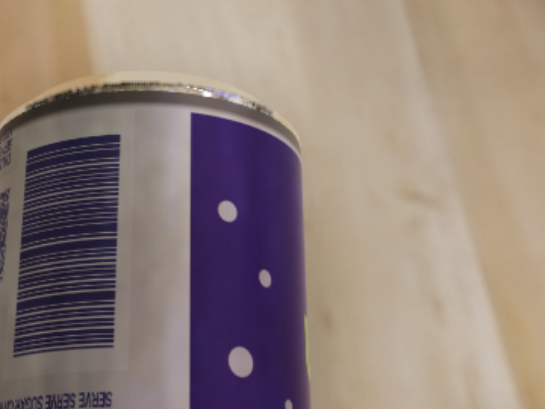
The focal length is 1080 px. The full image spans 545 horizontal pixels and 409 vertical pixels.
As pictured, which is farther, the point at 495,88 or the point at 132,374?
the point at 495,88

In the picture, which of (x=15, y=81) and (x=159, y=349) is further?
(x=15, y=81)

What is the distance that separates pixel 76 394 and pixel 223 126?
45mm

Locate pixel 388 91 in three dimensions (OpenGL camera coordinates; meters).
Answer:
(0.024, 0.023, -0.225)

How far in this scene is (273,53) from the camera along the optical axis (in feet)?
0.74

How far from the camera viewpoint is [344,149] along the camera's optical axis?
219 mm

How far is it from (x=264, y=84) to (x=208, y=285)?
0.258 feet

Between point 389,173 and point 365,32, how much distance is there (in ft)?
0.11

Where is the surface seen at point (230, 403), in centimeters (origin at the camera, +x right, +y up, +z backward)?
(-0.6, -2.7, -15.0)

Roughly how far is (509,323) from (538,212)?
24 millimetres

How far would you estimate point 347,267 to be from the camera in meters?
0.21

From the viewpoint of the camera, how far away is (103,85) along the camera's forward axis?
0.532 ft

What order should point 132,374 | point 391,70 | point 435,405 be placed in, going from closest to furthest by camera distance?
point 132,374, point 435,405, point 391,70

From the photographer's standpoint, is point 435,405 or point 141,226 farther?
point 435,405

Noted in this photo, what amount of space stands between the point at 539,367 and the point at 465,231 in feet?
0.10

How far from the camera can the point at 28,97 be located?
0.22m

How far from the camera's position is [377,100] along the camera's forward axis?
0.734ft

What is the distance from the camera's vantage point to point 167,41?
0.738ft

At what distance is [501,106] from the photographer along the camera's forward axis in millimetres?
225

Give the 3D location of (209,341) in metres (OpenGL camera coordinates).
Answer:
(-0.009, -0.019, -0.151)

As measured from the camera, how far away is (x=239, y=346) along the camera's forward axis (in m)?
0.15

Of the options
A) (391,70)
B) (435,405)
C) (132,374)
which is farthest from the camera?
(391,70)
